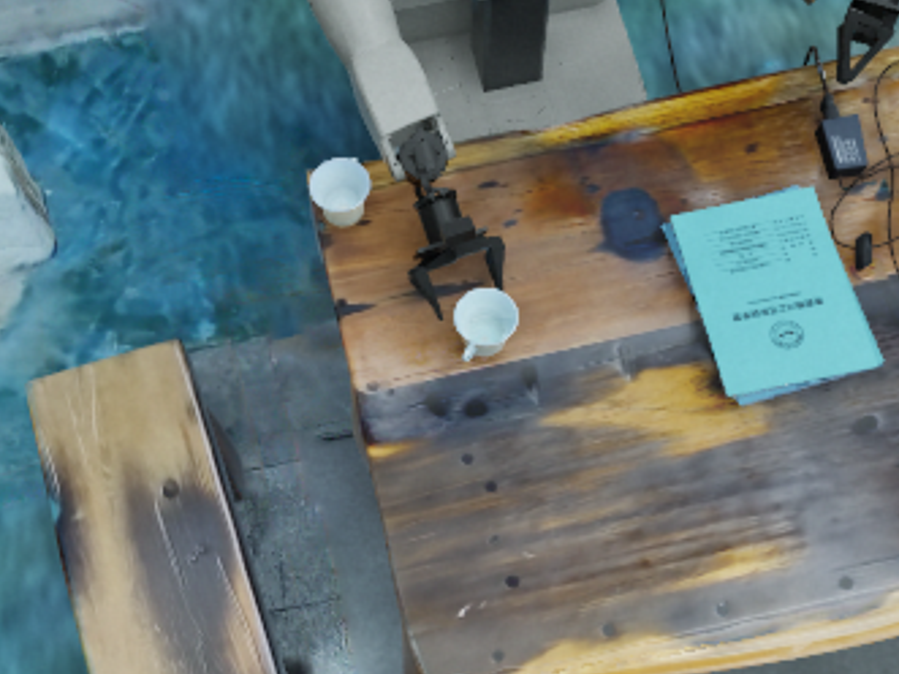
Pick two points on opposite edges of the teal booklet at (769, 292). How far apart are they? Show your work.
True size: about 21.2 cm
Edges: (701, 315), (841, 269)
Size in the image = sqrt((841 - 701)^2 + (315 - 269)^2) = 147 px
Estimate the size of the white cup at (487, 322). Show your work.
True size: about 9.1 cm
Edges: (479, 288), (494, 352)
Size in the image = sqrt((494 - 479)^2 + (352 - 288)^2) = 66 px
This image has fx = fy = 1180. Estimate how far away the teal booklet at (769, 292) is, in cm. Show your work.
Distance from the camera = focal length * true size / size in the image = 1180 * 21.2 / 147 = 170.2 cm
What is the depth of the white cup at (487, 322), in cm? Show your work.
Distance from the camera = focal length * true size / size in the image = 1180 * 9.1 / 66 = 162.7 cm
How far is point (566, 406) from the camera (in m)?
1.653
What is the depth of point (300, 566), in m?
2.309
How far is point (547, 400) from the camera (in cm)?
165.9
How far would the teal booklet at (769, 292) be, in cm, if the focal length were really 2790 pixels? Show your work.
Distance from the camera = focal length * true size / size in the image = 2790 * 21.2 / 147 = 402.4 cm
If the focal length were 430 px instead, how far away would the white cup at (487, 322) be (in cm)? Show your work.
Distance from the camera = focal length * true size / size in the image = 430 * 9.1 / 66 = 59.3 cm
